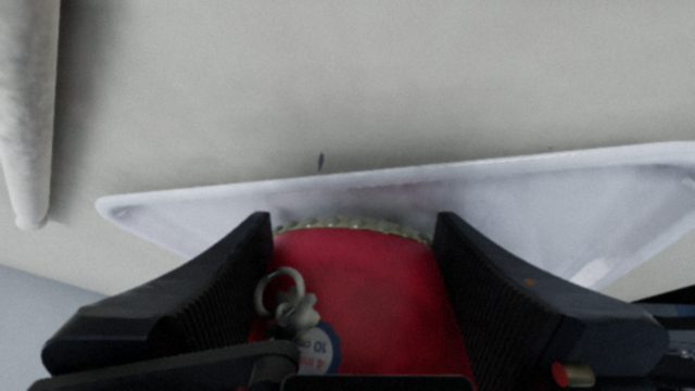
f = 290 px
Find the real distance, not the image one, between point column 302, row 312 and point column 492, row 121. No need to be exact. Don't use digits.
nine centimetres
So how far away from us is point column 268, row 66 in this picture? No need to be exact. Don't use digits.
eight centimetres
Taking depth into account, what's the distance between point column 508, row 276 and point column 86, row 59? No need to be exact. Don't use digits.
thirteen centimetres
